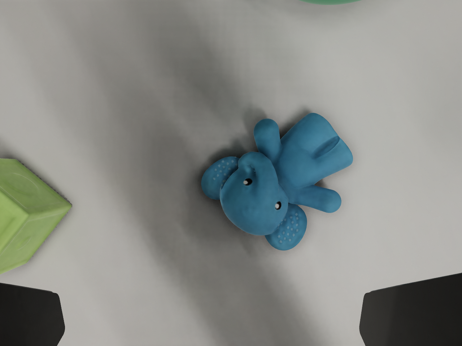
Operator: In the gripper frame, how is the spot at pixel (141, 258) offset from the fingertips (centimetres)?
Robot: left: 6 centimetres, down: 8 centimetres, forward: 15 centimetres
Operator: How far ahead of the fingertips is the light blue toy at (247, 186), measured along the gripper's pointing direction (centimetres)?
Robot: approximately 13 centimetres
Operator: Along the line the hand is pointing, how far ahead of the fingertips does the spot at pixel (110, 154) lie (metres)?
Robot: approximately 0.17 metres
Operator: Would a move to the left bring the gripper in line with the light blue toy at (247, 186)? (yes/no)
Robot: no
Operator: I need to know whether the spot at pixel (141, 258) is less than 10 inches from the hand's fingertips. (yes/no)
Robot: yes
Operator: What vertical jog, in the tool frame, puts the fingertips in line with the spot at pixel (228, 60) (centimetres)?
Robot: up: 5 centimetres
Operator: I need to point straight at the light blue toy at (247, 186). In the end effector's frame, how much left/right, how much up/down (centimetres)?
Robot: right: 1 centimetre, then down: 2 centimetres
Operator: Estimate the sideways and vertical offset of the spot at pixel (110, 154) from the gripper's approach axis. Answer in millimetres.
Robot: left: 81 millimetres, down: 13 millimetres
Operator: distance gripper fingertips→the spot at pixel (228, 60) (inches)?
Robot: approximately 8 inches
